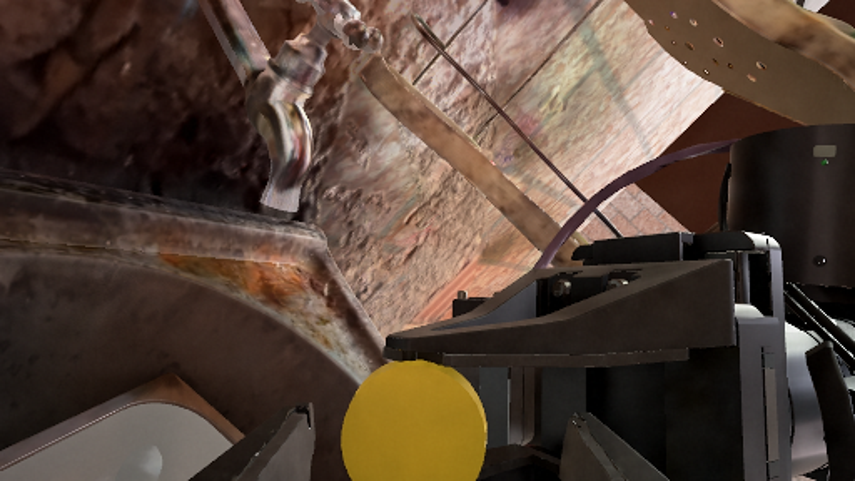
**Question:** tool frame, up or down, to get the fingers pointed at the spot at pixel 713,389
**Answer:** down

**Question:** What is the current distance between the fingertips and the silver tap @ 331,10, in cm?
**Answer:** approx. 19.0 cm

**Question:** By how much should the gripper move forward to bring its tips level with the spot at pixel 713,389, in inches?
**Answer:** approx. 1.1 in

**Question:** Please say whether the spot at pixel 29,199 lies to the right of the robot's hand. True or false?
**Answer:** false

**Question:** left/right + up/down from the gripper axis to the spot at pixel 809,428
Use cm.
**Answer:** right: 10.8 cm, down: 3.6 cm

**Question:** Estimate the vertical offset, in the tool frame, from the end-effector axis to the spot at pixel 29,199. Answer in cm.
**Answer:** down: 4.0 cm

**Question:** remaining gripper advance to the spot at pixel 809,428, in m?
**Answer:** approx. 0.042 m

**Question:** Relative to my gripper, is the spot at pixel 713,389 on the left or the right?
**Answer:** right

